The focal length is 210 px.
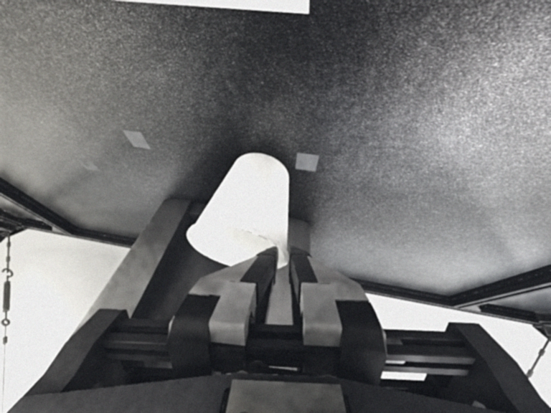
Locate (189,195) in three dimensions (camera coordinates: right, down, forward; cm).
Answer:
(-11.5, -1.5, 28.0)

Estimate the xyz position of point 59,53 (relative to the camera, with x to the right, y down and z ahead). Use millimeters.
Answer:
(-159, -113, 154)

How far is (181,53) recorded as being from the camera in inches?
5.47

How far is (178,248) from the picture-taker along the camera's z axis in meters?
0.265

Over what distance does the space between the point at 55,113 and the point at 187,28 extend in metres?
0.179

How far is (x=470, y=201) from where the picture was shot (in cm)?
19.7

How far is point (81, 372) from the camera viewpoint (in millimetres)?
67

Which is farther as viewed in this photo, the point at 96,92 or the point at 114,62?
the point at 96,92

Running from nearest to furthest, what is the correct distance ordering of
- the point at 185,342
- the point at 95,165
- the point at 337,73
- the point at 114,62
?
the point at 185,342 → the point at 337,73 → the point at 114,62 → the point at 95,165

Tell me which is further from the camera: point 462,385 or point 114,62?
point 114,62

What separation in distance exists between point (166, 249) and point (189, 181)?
0.083m

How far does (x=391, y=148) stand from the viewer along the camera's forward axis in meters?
0.167

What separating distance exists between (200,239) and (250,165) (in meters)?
0.072

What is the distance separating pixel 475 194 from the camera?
7.48 inches

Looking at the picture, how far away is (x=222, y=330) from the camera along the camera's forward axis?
2.73 inches

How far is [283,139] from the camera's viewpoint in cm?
17.9

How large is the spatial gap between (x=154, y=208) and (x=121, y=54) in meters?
0.228
